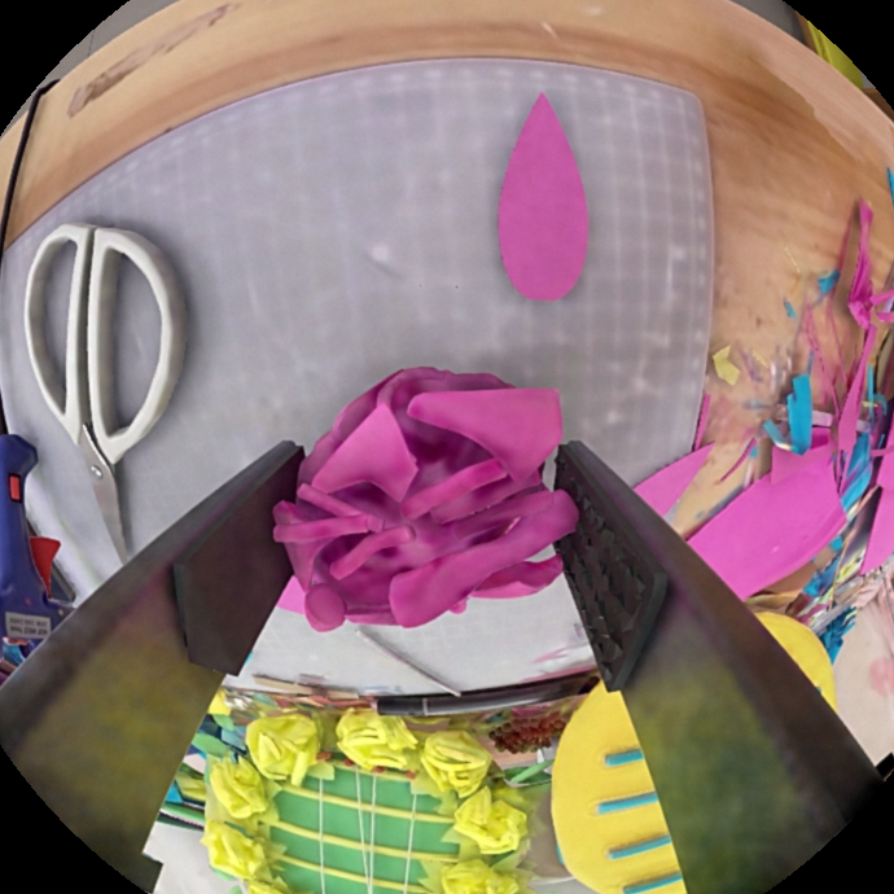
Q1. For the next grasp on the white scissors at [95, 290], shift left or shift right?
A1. I'm going with left.

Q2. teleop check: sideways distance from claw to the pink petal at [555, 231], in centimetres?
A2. My estimate is 3.4 centimetres right.

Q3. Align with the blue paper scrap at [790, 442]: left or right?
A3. For the blue paper scrap at [790, 442], it's right.

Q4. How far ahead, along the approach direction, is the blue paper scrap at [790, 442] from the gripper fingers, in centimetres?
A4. Estimated 3.6 centimetres.

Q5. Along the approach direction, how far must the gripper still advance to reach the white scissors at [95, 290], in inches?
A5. 0.2 inches in the pointing direction.

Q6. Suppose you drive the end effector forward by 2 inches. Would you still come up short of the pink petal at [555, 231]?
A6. No

